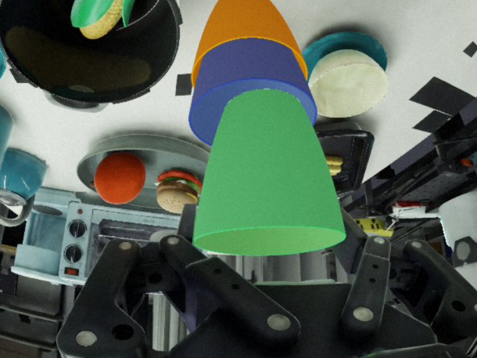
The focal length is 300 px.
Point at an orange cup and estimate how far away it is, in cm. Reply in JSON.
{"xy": [265, 17], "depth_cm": 17.2}
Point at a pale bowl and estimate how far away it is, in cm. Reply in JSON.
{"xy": [364, 79], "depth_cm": 27.1}
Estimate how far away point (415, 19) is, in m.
0.210
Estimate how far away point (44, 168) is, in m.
0.497
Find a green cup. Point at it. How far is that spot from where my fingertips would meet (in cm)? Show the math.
Where the fingertips would meet: at (262, 215), depth ≈ 17.0 cm
Green cup: at (279, 212), depth ≈ 11.4 cm
Forward = object depth - fingertip depth = 11.4 - 17.0 = -5.6 cm
Right of the fingertips ≈ -0.3 cm
Down from the fingertips ≈ -1.2 cm
Distance = sqrt(forward^2 + right^2 + down^2) = sqrt((-5.6)^2 + (-0.3)^2 + (-1.2)^2) = 5.7 cm
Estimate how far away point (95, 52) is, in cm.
22.1
